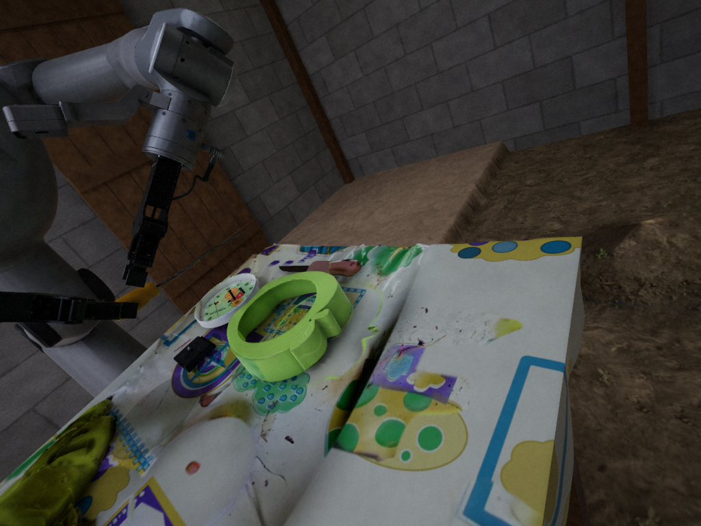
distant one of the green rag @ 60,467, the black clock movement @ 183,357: black clock movement
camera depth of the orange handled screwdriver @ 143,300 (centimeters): 39.7
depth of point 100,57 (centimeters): 60.7
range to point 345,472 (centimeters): 26.9
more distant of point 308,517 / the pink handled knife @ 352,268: pink handled knife @ 352,268
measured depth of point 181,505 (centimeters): 30.6
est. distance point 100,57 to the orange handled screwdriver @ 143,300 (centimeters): 51.1
